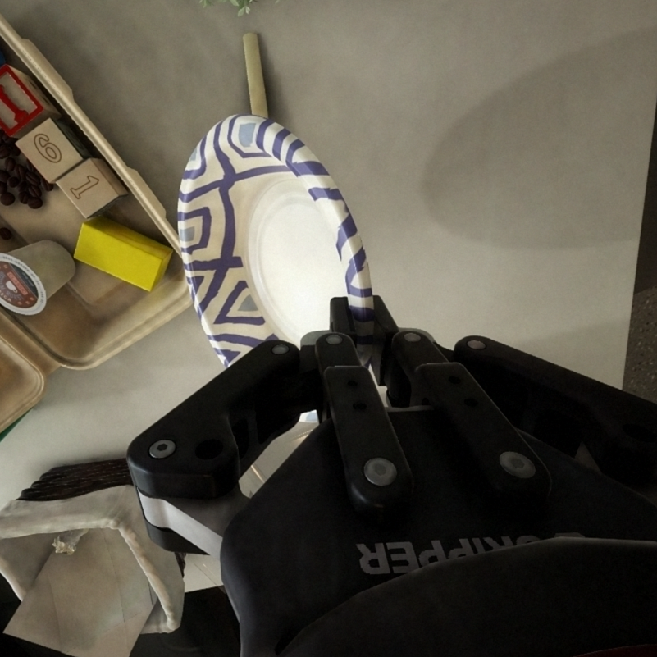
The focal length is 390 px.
Relative to the wooden cube at (57, 143), the lined basket at (83, 485) is further back by 0.124 m.
Relative to the spot at pixel (618, 362), the spot at pixel (641, 353) is further back by 0.909 m.
Relative to the spot at pixel (174, 495), the spot at pixel (444, 344) is further back by 0.309 m.
Relative to the spot at pixel (338, 306), the small cup at (8, 283) is further back by 0.118 m.
